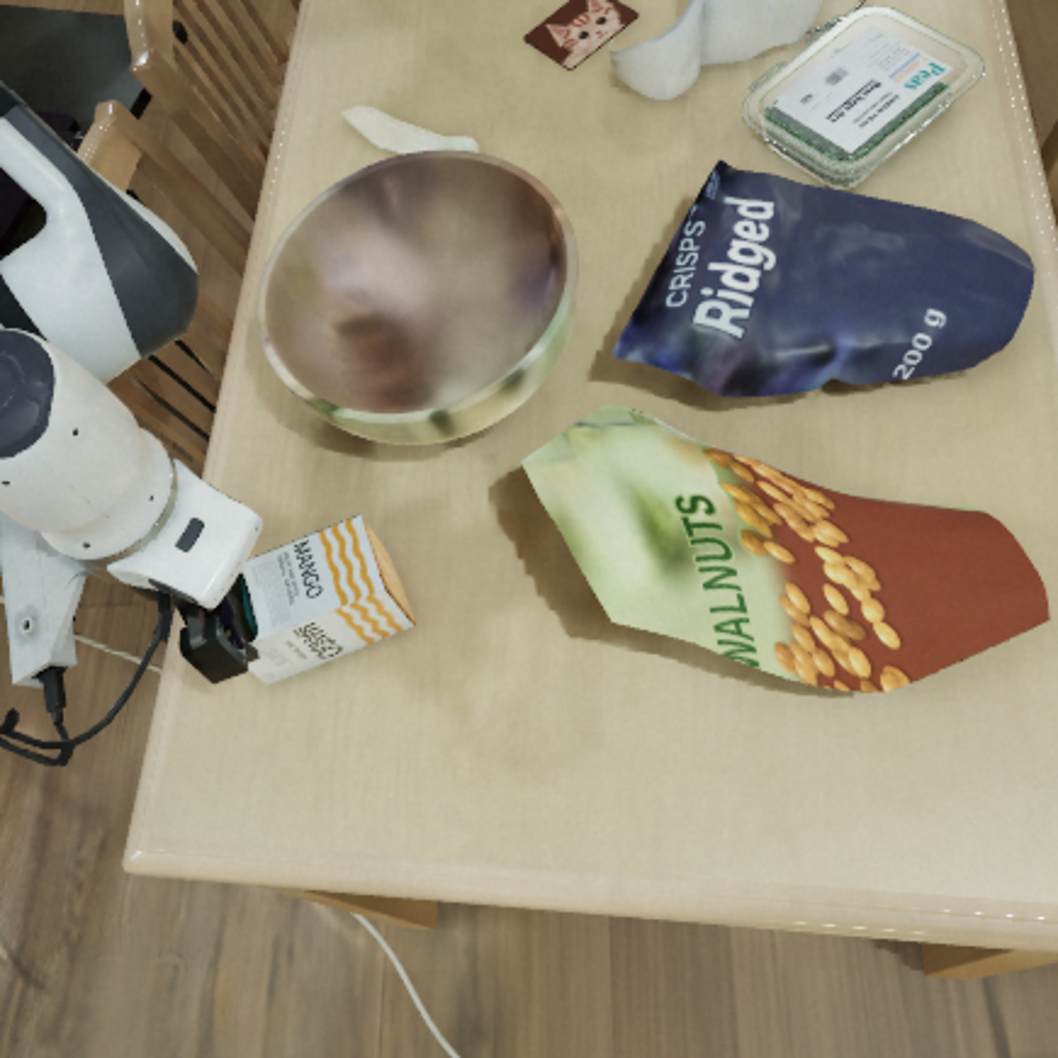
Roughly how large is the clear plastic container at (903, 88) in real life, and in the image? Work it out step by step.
Physical size ≈ 17.7 cm
Edge pixels: (778, 155), (931, 27)
Apparent size = √((931 − 778)² + (155 − 27)²) = 199 px
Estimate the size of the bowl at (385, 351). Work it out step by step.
Physical size ≈ 27.7 cm
Edge pixels: (310, 408), (538, 180)
Apparent size = √((538 − 310)² + (408 − 180)²) = 322 px
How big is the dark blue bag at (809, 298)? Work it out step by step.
Physical size ≈ 27.2 cm
Edge pixels: (659, 264), (1006, 343)
Apparent size = √((1006 − 659)² + (343 − 264)²) = 356 px
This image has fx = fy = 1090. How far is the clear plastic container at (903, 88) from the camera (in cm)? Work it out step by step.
Distance from the camera = focal length × physical size ÷ apparent size = 1090 × 17.7 ÷ 199 = 96.9 cm
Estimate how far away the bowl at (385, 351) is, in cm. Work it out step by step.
Distance from the camera = focal length × physical size ÷ apparent size = 1090 × 27.7 ÷ 322 = 93.8 cm
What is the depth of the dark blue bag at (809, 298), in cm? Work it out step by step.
Distance from the camera = focal length × physical size ÷ apparent size = 1090 × 27.2 ÷ 356 = 83.3 cm
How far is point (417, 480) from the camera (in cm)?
96.2
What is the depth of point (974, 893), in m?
0.709
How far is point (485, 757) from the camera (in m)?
0.831
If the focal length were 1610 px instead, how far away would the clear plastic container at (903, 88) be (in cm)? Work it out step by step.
Distance from the camera = focal length × physical size ÷ apparent size = 1610 × 17.7 ÷ 199 = 143.2 cm
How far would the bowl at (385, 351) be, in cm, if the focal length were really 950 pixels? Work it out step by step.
Distance from the camera = focal length × physical size ÷ apparent size = 950 × 27.7 ÷ 322 = 81.7 cm
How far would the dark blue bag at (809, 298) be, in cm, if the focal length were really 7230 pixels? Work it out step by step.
Distance from the camera = focal length × physical size ÷ apparent size = 7230 × 27.2 ÷ 356 = 552.4 cm
